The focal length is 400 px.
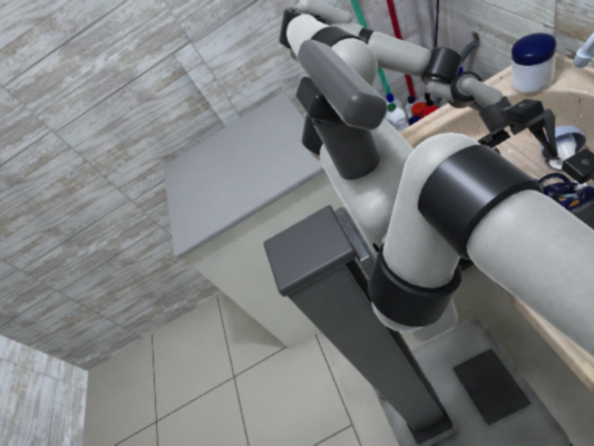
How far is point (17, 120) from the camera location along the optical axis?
4.704ft

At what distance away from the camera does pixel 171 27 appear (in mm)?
1391

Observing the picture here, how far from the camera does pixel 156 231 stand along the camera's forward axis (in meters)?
1.92

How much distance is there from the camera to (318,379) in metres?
1.77

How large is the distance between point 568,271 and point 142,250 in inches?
76.72

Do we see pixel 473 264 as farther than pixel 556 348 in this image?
Yes

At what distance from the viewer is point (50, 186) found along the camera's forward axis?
162.3 cm

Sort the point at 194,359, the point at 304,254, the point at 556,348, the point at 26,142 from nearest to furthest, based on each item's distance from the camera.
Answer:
the point at 304,254 < the point at 556,348 < the point at 26,142 < the point at 194,359

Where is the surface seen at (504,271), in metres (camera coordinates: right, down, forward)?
(0.159, 0.037, 0.301)

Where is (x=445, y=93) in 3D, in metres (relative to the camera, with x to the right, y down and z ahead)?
(0.285, -0.249, 0.753)

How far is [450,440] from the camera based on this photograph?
1243 millimetres

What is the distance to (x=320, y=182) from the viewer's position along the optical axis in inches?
51.67

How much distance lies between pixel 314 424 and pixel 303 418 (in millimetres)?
58

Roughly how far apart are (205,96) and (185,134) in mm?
184

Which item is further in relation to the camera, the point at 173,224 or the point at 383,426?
the point at 383,426

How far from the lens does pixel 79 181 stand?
1645 mm

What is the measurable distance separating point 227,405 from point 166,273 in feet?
2.41

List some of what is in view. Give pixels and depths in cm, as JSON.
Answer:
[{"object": "white jar", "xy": [528, 77], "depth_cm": 97.7}, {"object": "grey tap spout", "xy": [591, 45], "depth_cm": 60.4}]
